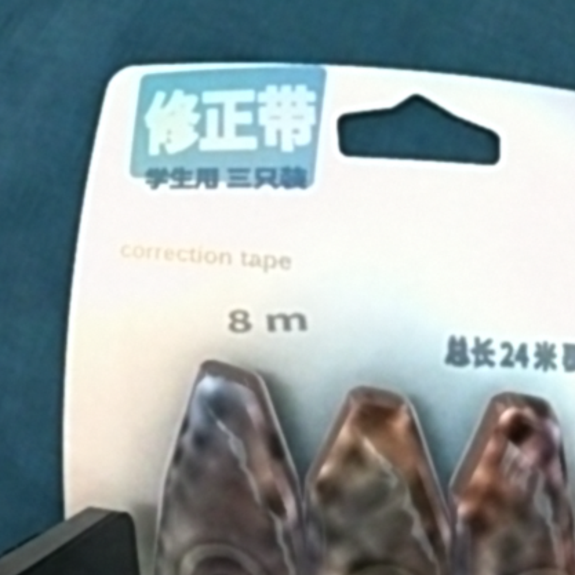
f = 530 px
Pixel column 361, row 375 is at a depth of 8.7 centimetres.
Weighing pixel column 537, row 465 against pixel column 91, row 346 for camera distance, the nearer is pixel column 537, row 465.
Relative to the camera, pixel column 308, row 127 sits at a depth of 9.2 centimetres.
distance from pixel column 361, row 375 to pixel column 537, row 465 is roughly 3.2 centimetres
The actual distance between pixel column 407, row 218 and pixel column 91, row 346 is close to 6.2 centimetres.
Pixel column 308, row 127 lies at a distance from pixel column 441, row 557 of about 7.5 centimetres.
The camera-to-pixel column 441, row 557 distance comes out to 7.0 centimetres.
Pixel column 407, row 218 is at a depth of 8.8 centimetres.
